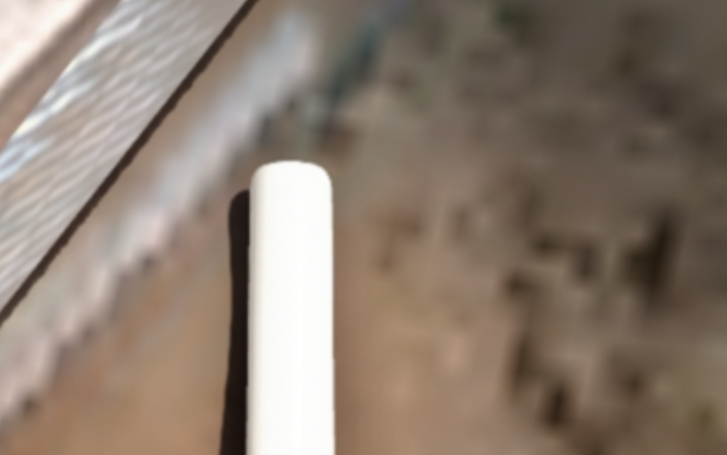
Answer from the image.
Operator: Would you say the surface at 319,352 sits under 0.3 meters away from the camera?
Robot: yes
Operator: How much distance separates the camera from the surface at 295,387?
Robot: 0.177 meters
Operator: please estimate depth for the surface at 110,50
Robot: 0.129 meters
